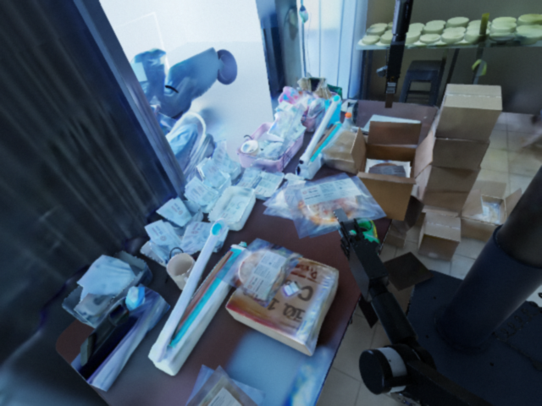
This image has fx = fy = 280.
The estimated distance from the pizza pouch seen at (303, 207) to the white rectangular packet seen at (190, 231) is 51.9 centimeters.
Looking through the camera, the white rectangular packet seen at (190, 231) is about 107.1 centimeters away.
Between the pizza pouch seen at (303, 207) and the spot at pixel (131, 211), the lens is nearest to the pizza pouch seen at (303, 207).
The z-distance from the camera to the brown cardboard box seen at (398, 134) is 98.5 centimeters.
Of the spot at pixel (88, 92) and the spot at pixel (229, 238), the lower depth value goes to the spot at pixel (88, 92).
In this image, the spot at pixel (467, 253) is behind the spot at pixel (41, 34) by roughly 97.8 centimeters.
The spot at pixel (512, 397) and the brown cardboard box seen at (398, 134) sit about 99.9 centimeters from each other.
The spot at pixel (131, 211) lies at a distance from the spot at pixel (88, 92) of about 42.6 centimeters.
